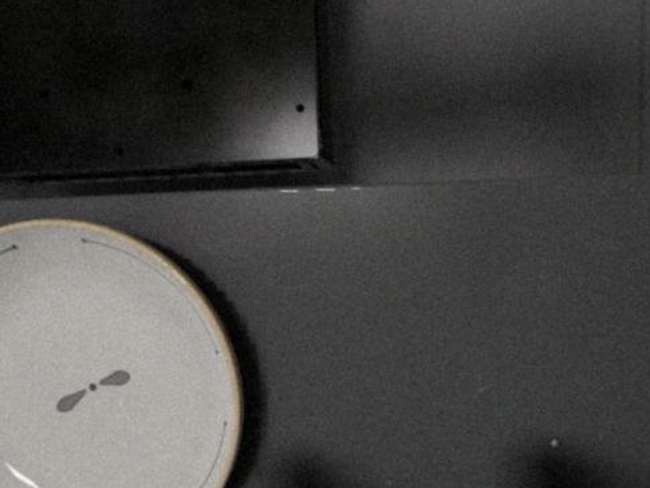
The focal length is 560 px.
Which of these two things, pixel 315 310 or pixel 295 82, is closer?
pixel 315 310

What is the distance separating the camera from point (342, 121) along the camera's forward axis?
1.11 meters

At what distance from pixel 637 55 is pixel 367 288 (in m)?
0.98

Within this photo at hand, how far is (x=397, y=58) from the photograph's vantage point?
1093 mm

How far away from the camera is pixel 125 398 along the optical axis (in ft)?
1.07

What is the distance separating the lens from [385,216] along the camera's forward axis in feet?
1.02

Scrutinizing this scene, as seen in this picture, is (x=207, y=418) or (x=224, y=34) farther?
(x=224, y=34)

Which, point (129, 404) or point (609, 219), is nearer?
point (609, 219)

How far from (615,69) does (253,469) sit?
103.0 centimetres

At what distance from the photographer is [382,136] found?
110.1 centimetres

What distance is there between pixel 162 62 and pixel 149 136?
0.09 m

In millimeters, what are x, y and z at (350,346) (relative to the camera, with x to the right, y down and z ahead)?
(15, 59, 316)

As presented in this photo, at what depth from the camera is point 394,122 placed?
1098mm

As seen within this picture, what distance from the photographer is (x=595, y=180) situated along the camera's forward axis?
0.975ft

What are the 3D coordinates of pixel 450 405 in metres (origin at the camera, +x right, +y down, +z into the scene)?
(0.071, 0.092, 0.310)

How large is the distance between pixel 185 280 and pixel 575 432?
0.748 feet

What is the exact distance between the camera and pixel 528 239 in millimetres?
302
